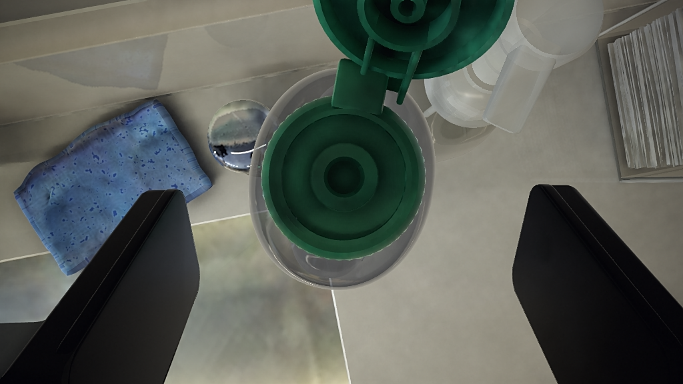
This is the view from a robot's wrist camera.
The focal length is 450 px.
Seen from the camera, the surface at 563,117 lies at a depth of 300mm.
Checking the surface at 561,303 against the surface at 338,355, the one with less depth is the surface at 561,303.
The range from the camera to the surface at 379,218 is 82mm.
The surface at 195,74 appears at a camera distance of 265mm.
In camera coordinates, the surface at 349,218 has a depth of 82mm.
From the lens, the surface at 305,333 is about 469mm away.
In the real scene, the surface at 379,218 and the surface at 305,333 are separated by 416mm, point to point.
